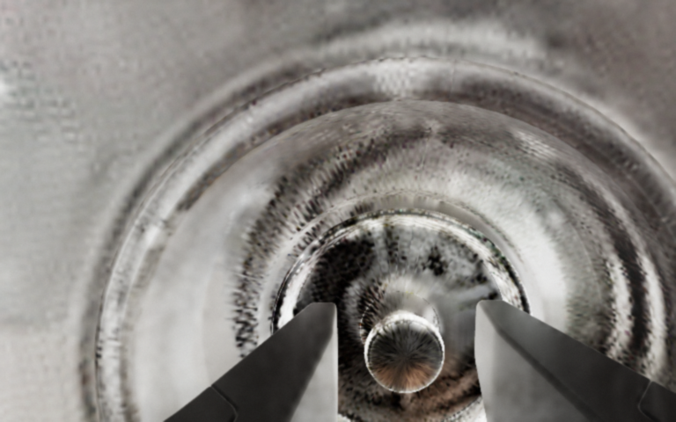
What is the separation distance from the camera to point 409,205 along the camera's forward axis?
4.67 inches

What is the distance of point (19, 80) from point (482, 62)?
0.061 metres

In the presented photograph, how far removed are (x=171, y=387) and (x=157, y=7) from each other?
0.059 m

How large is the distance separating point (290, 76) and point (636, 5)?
0.148 feet

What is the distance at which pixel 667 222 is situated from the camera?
90mm

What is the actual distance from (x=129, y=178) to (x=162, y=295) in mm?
20

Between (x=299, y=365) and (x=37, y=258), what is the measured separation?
0.041 meters

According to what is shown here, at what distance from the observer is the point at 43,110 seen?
0.090 meters

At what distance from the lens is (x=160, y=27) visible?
8.8 cm

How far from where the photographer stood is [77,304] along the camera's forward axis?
94 mm

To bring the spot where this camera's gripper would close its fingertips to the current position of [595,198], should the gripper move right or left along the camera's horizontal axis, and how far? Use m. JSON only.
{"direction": "right", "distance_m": 0.028}

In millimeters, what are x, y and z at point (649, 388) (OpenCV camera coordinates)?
(33, 19, 71)

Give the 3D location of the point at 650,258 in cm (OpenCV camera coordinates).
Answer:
(4.5, 0.7, 9.7)

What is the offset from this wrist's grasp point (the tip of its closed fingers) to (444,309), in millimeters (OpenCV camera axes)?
(8, -3, 9)

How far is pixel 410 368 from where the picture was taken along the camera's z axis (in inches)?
4.12

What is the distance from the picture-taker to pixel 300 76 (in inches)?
3.51

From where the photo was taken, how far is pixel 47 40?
88mm

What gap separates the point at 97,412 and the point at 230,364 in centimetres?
2.6

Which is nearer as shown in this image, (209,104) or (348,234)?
(209,104)

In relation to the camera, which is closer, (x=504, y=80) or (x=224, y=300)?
(x=504, y=80)

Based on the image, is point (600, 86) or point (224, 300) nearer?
point (600, 86)

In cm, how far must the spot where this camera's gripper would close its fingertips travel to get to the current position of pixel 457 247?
1.8

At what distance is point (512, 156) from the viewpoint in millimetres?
106

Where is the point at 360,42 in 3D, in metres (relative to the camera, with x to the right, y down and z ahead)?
(0.003, -0.022, 0.088)
